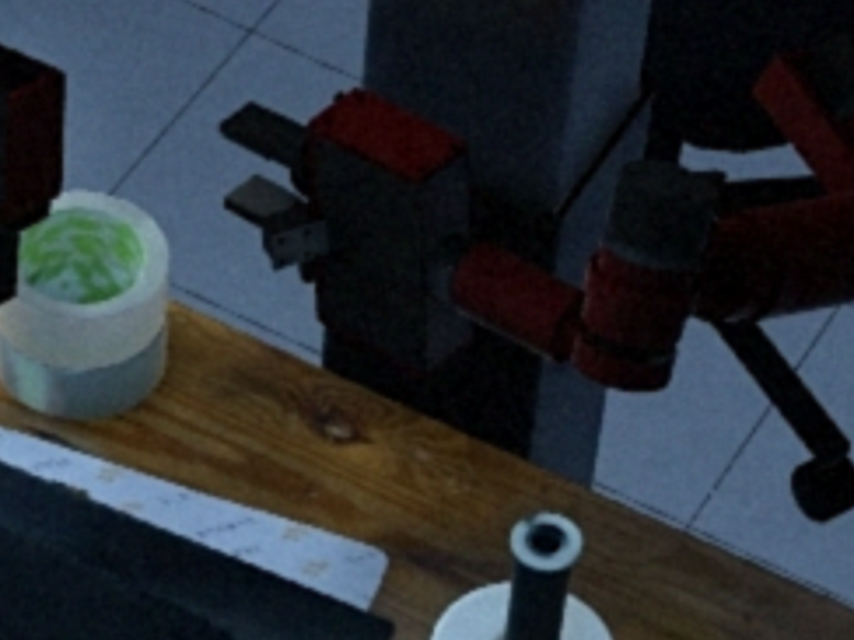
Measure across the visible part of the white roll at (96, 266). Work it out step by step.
Real span ≈ 11.3 cm
Edge pixels: (60, 366), (121, 199)
Span in the image = sqrt((121 - 60)^2 + (366 - 199)^2) = 178 px
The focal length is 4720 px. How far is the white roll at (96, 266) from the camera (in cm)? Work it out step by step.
Distance = focal length * real span / span in the image = 4720 * 11.3 / 178 = 299.6 cm
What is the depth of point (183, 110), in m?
4.18
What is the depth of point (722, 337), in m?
4.00
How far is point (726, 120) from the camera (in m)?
3.58
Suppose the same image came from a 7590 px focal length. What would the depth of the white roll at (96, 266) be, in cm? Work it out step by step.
Distance = focal length * real span / span in the image = 7590 * 11.3 / 178 = 481.8 cm
